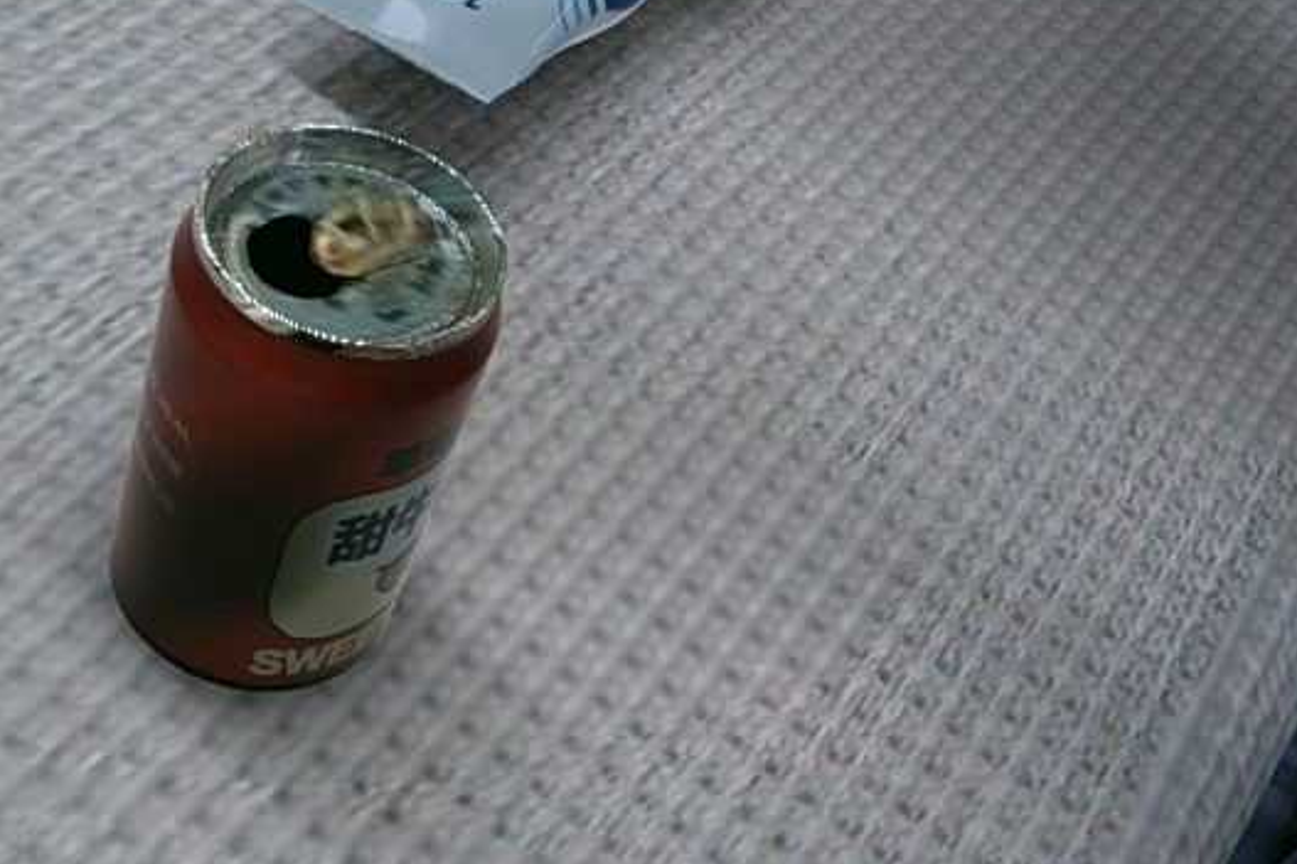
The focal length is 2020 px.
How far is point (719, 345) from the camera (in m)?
0.439
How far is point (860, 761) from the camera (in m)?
0.372
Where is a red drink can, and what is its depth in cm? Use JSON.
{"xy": [289, 363], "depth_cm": 29.2}
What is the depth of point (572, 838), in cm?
34.6
